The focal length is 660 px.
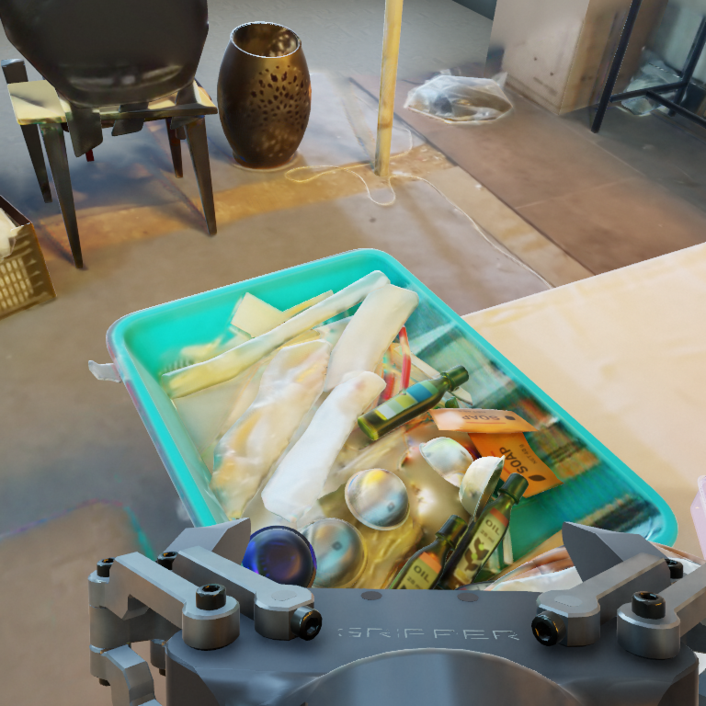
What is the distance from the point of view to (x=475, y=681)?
0.082 meters

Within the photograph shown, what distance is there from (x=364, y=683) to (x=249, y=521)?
0.460 ft

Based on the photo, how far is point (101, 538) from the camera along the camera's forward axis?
4.367 ft

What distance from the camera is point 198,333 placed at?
67.2cm

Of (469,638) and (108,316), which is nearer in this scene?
(469,638)

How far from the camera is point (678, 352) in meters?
0.760

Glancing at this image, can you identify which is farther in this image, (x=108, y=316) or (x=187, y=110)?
(x=108, y=316)

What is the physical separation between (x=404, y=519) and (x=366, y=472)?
0.050m

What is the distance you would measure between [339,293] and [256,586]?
0.586 meters

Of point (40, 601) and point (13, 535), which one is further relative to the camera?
point (13, 535)

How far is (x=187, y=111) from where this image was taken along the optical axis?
1720 millimetres

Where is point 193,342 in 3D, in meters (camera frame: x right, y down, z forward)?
(-0.163, -0.011, 0.672)

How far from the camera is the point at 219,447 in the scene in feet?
1.864

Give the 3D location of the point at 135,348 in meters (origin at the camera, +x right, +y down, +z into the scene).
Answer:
(-0.210, -0.004, 0.633)

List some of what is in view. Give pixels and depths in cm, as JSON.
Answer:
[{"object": "soap packet", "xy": [464, 422], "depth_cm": 58.1}, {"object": "dark green bottle", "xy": [430, 392], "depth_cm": 60.0}, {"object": "bowl", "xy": [388, 503], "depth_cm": 52.5}]

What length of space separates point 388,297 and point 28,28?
130.4 centimetres

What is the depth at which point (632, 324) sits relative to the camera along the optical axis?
2.606ft

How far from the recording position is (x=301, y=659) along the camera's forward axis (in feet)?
0.364
